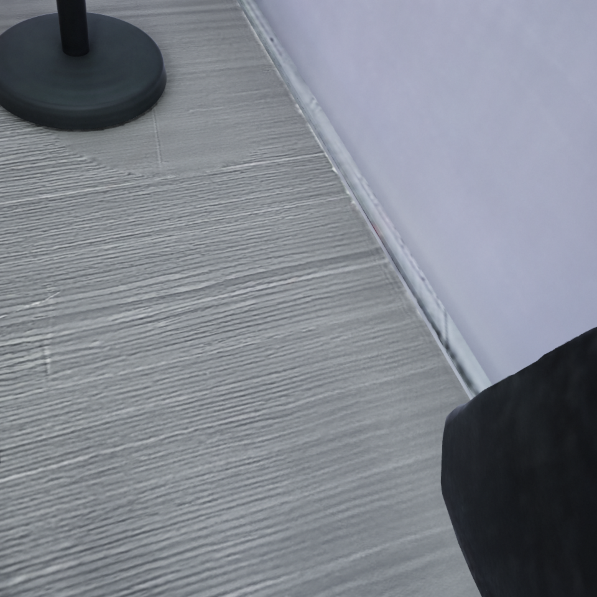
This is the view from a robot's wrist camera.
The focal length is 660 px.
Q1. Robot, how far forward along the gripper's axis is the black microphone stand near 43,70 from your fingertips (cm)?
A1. Around 34.7 centimetres

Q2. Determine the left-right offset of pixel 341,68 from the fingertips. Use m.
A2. 0.071 metres right

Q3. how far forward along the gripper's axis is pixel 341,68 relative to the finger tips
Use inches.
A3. Around 17.0 inches

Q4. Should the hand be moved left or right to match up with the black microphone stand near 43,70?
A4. Left

